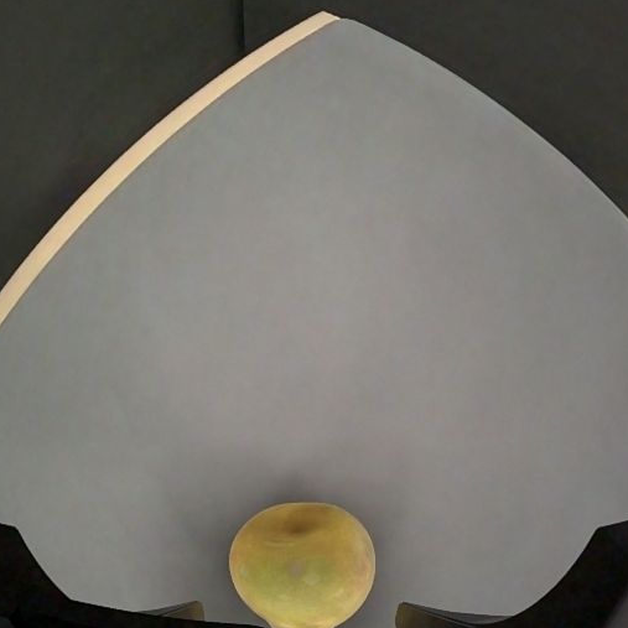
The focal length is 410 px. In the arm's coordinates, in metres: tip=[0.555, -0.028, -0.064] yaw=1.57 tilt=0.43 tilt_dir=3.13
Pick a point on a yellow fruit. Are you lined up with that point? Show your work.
Yellow fruit: at (273, 561)
Where the gripper would land: (299, 597)
Offset right in the picture ≈ -0.012 m
Offset up in the picture ≈ 0.014 m
Picture right, in the arm's axes = (cos(yaw), sin(yaw)) = (cos(1.57), sin(1.57)) = (0.001, 1.000)
Picture up, in the arm's axes = (-sin(yaw), cos(yaw)) = (-1.000, 0.001)
Move = offset right × picture right + offset up × picture up = -0.012 × (0.001, 1.000) + 0.014 × (-1.000, 0.001) = (-0.014, -0.012) m
New position = tip + move = (0.555, -0.028) + (-0.014, -0.012) = (0.541, -0.040) m
Distance to move = √((-0.014)² + (-0.012)²) = 0.018 m
Lined up (within 0.02 m)? 0.018 < 0.02, so yes
